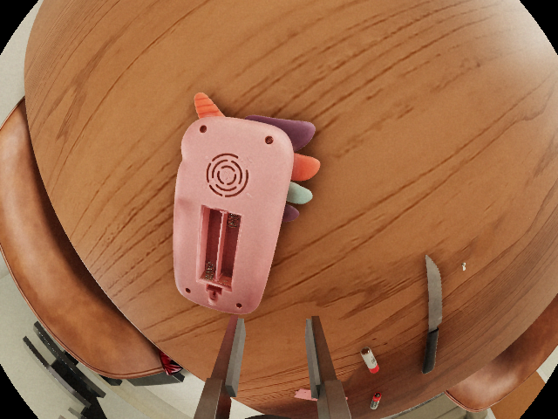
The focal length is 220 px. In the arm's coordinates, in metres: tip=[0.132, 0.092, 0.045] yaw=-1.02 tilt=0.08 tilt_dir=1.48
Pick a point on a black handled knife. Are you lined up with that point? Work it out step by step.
Black handled knife: pixel (432, 269)
Going straight down, the gripper lands at: (280, 280)
Offset right in the image ≈ 0.125 m
Offset up in the image ≈ 0.008 m
Image right, in the arm's axes = (cos(yaw), sin(yaw)) = (cos(-1.02), sin(-1.02)) = (0.523, -0.852)
Image up, in the arm's axes = (-sin(yaw), cos(yaw)) = (0.852, 0.523)
Move = offset right × image right + offset up × image up = 0.125 × (0.523, -0.852) + 0.008 × (0.852, 0.523) = (0.072, -0.102) m
New position = tip + move = (0.132, 0.092) + (0.072, -0.102) = (0.204, -0.010) m
Length of the move = √(0.072² + (-0.102)²) = 0.125 m
Lined up (within 0.02 m)? 0.125 ≥ 0.02, so no
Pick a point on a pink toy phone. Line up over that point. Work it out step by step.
Pink toy phone: pixel (246, 202)
Going straight down, the gripper lands at: (280, 280)
Offset right in the image ≈ -0.016 m
Offset up in the image ≈ 0.065 m
Image right, in the arm's axes = (cos(yaw), sin(yaw)) = (cos(-1.02), sin(-1.02)) = (0.523, -0.852)
Image up, in the arm's axes = (-sin(yaw), cos(yaw)) = (0.852, 0.523)
Move = offset right × image right + offset up × image up = -0.016 × (0.523, -0.852) + 0.065 × (0.852, 0.523) = (0.047, 0.048) m
New position = tip + move = (0.132, 0.092) + (0.047, 0.048) = (0.179, 0.140) m
Length of the move = √(0.047² + 0.048²) = 0.067 m
Already lined up (within 0.02 m)? 0.067 ≥ 0.02, so no
